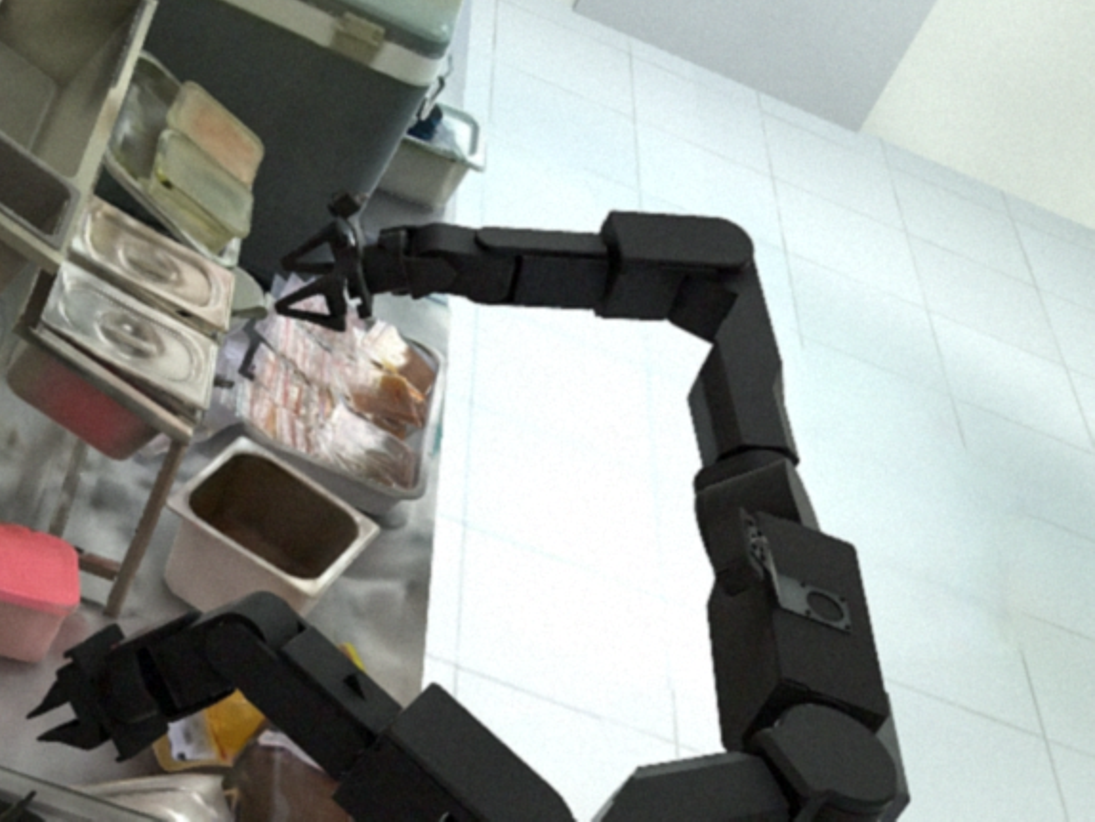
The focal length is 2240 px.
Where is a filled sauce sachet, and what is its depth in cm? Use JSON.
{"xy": [384, 460], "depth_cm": 243.3}
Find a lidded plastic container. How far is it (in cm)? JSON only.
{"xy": [231, 151], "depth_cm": 238.3}
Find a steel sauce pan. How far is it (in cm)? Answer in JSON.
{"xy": [298, 521], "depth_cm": 225.9}
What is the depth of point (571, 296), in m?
2.503
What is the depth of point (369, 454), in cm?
242.9
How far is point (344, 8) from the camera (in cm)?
253.3
